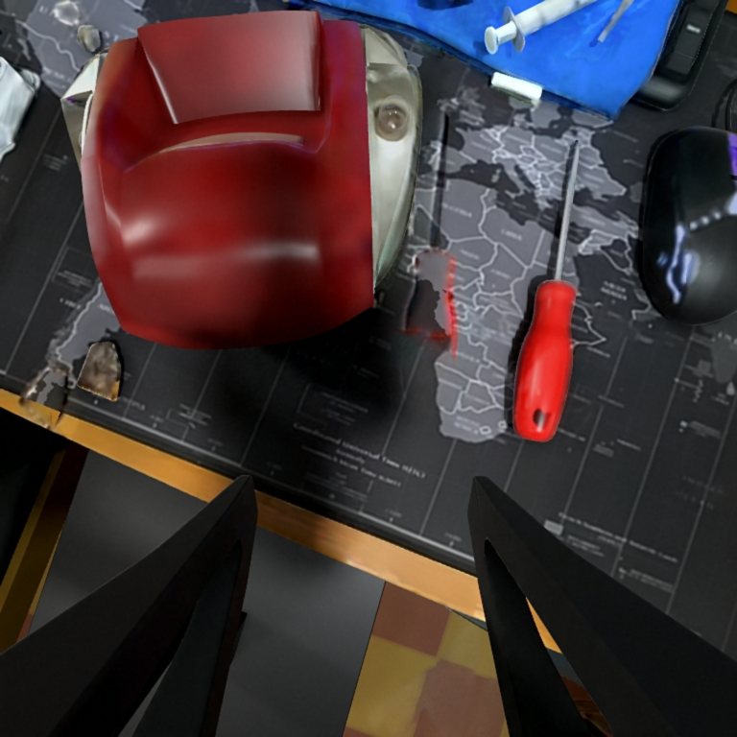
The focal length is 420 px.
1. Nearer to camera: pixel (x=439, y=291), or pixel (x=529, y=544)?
pixel (x=529, y=544)
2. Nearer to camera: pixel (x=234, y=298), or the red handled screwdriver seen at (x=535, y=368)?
pixel (x=234, y=298)
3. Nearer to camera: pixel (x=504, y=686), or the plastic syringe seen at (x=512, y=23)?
pixel (x=504, y=686)
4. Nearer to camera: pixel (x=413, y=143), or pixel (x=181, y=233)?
pixel (x=181, y=233)
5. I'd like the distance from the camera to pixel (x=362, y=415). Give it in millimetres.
259 mm
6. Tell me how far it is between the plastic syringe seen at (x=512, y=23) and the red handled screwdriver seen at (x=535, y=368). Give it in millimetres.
192 mm
